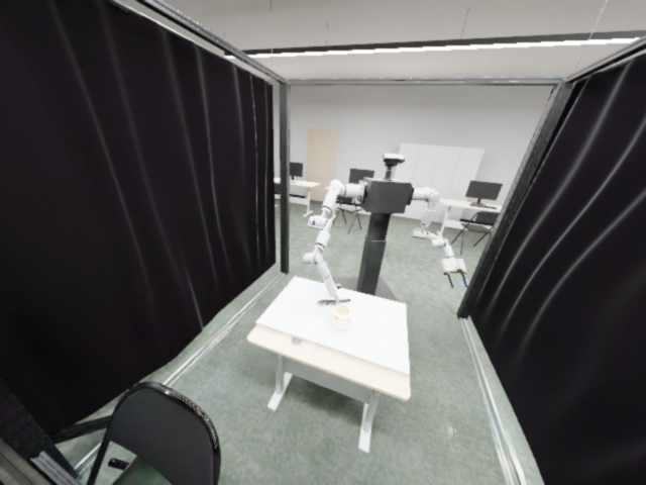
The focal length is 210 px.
Which one's nearer, the folding chair near column 167, row 439 or the cream ribbed cup near column 340, row 321?
the folding chair

how far between the folding chair near column 167, row 439 and the spot at column 242, row 284
1619 millimeters

Tell me if the spot at column 122, row 357 is nearer to the camera than 2000 millimeters. (Y/N)
Y

Please compute the straight-line distance between the cream ribbed cup near column 340, row 321 and the spot at column 226, row 463.
934 millimeters

I'd like the distance from the camera to the spot at column 226, row 463.
1085 millimeters

How far from the camera would you say the spot at column 242, row 284 is?
2210 millimeters

